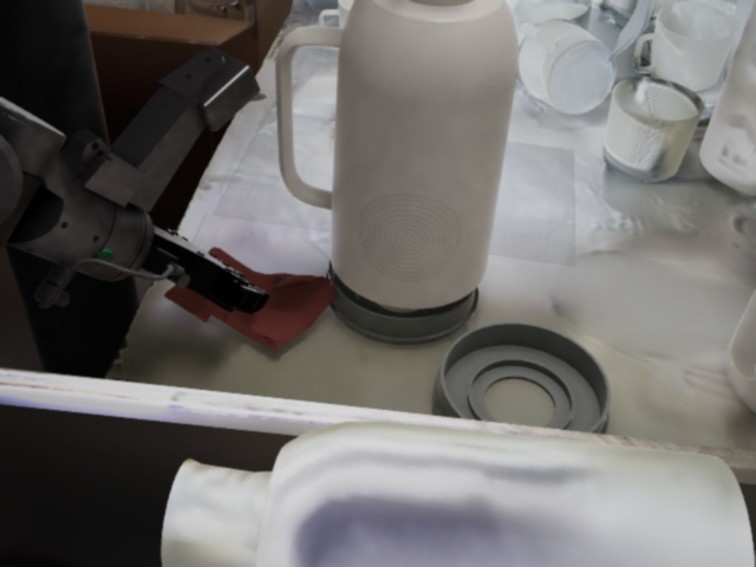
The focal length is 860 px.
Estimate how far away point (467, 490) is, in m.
0.40
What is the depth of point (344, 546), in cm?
39.4
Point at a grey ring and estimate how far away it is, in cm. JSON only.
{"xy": [573, 403], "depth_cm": 63.9}
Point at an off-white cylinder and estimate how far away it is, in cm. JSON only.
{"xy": [649, 139], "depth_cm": 85.2}
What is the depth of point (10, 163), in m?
0.43
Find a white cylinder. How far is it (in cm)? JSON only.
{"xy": [552, 63], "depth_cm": 90.4}
